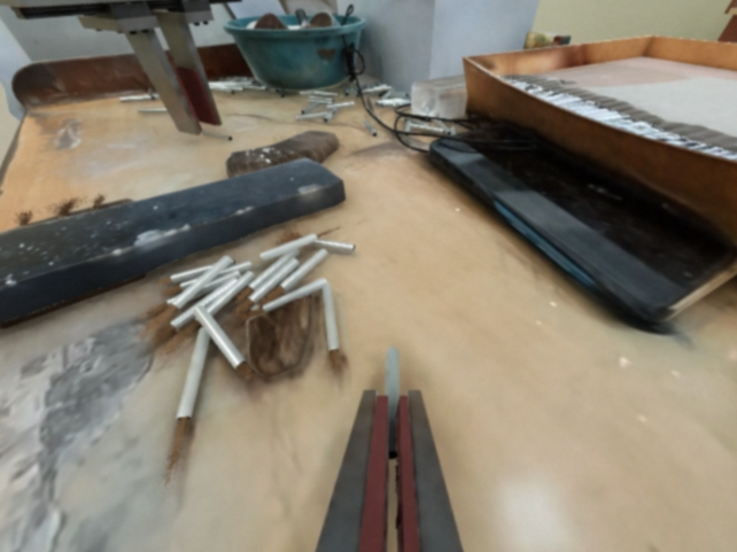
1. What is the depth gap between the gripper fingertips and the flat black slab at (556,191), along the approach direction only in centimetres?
10.6 cm
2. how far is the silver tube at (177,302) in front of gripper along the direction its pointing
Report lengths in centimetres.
4.6 cm
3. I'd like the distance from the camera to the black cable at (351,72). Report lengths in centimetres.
34.5 cm
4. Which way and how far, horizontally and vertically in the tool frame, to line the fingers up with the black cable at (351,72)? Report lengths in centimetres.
left: 5.1 cm, up: 24.1 cm
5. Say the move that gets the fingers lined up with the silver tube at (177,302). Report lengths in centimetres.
left: 8.8 cm, up: 2.3 cm
